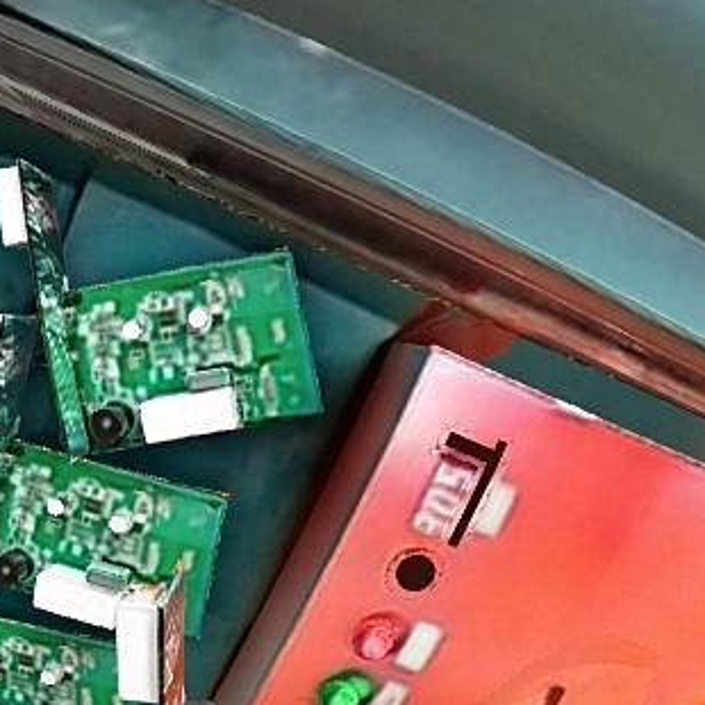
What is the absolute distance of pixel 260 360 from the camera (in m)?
0.238

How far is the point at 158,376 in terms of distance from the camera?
0.235m

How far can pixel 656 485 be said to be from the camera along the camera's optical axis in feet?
0.618

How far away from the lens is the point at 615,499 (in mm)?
187

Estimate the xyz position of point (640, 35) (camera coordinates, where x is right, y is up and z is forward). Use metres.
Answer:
(0.102, 0.105, 0.213)

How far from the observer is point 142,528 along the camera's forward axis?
0.779 feet

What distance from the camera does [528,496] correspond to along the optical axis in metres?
0.185

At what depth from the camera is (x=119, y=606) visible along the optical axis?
147mm

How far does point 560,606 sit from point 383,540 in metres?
0.056

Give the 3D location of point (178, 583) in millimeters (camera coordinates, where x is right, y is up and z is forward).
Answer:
(-42, -58, 166)

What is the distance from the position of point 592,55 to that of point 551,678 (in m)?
0.196

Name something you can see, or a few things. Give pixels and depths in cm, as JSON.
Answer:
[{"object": "green circuit board", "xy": [112, 519], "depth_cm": 23.0}]

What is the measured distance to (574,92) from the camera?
8.33 inches

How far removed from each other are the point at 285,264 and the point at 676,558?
0.518ft
